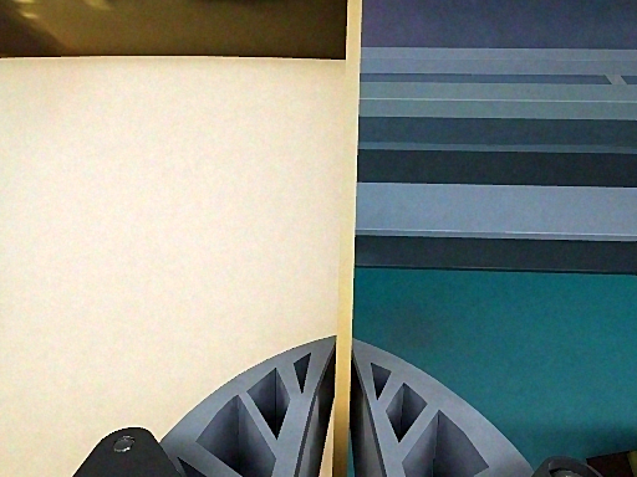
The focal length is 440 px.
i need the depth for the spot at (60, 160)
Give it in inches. Around 6.8 inches.
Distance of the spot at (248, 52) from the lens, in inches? Looks like 6.6 inches.
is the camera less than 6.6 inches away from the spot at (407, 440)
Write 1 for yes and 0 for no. 1
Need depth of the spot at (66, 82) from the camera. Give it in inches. Depth: 6.9 inches.
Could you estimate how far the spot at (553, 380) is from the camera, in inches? Somewhere near 20.6 inches.
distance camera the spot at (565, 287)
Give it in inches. I'd estimate 23.1 inches.
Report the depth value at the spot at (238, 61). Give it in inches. Estimated at 6.8 inches.
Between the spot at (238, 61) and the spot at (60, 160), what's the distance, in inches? Around 3.2 inches.
